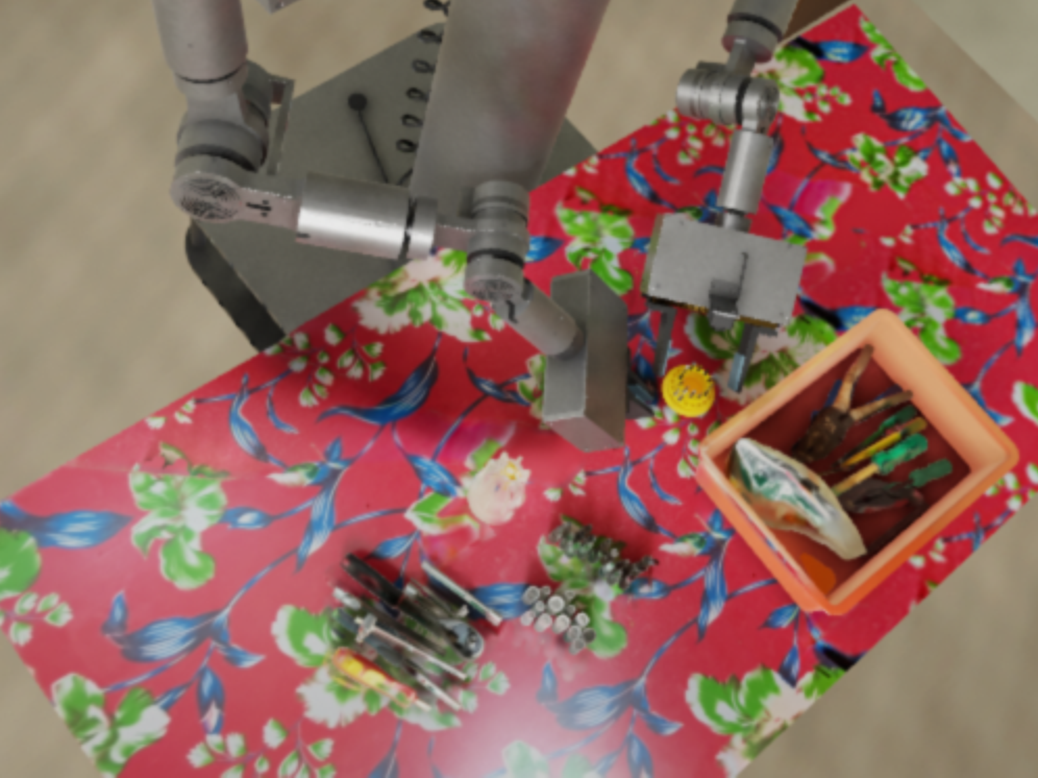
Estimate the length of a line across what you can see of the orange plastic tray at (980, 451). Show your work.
True size ~ 20.6 cm
Opposite edges: (781, 380), (923, 544)
Size in the image = sqrt((923 - 781)**2 + (544 - 380)**2) = 217 px
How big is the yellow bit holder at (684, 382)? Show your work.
True size ~ 5.4 cm
Opposite edges: (688, 365), (688, 417)
Size in the image = 417 - 365 = 52 px
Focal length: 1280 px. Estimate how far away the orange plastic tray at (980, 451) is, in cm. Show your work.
Depth = focal length * true size / size in the image = 1280 * 20.6 / 217 = 121.5 cm
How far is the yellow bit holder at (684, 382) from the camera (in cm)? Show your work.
Depth = focal length * true size / size in the image = 1280 * 5.4 / 52 = 132.9 cm
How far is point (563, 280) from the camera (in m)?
1.23
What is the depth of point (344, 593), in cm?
116.6
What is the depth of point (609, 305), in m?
1.24
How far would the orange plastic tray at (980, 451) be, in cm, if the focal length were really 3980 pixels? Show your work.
Depth = focal length * true size / size in the image = 3980 * 20.6 / 217 = 377.8 cm
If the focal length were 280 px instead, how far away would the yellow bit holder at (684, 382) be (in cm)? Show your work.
Depth = focal length * true size / size in the image = 280 * 5.4 / 52 = 29.1 cm
